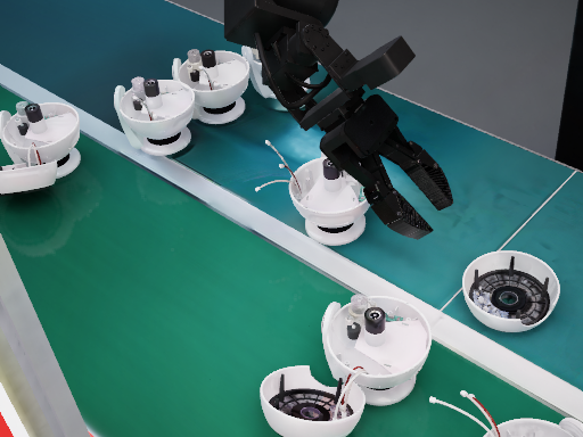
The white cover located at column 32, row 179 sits 1.29 meters from the camera.
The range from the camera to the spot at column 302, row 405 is 1.00 meters.
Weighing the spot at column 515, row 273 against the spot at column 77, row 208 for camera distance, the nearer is the spot at column 515, row 273.
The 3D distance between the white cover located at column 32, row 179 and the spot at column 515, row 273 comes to 0.71 meters.
